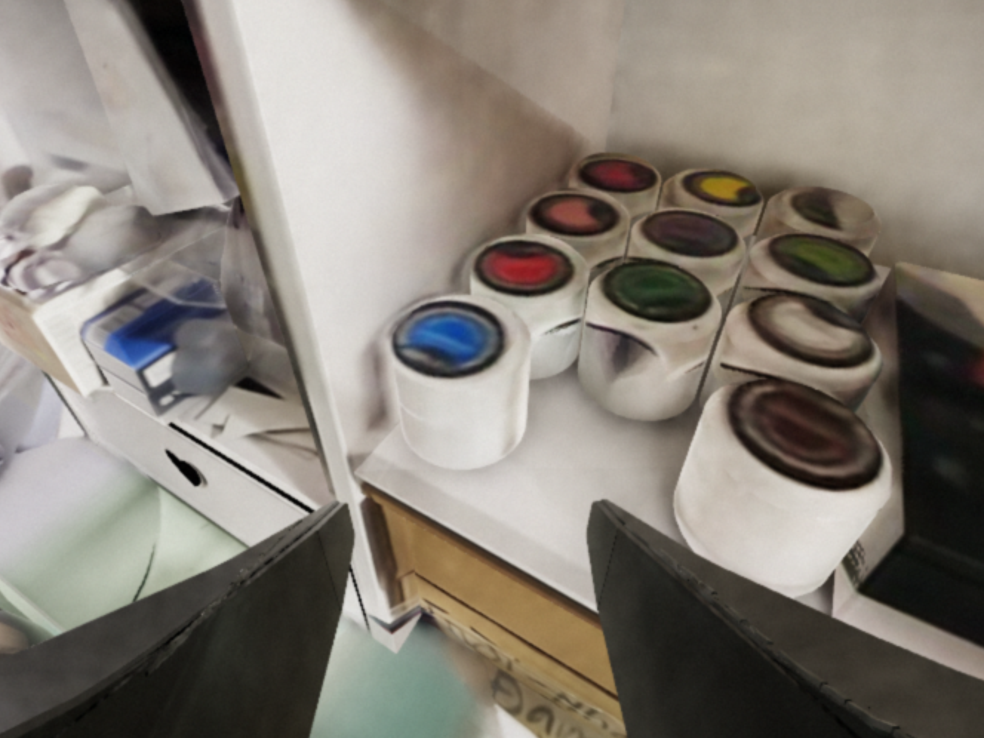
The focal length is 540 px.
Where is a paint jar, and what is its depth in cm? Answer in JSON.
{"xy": [455, 338], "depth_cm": 13.7}
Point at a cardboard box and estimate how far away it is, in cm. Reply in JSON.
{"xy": [583, 704], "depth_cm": 19.5}
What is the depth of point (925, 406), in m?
0.120
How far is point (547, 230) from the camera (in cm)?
18.5
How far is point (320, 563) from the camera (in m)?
0.086
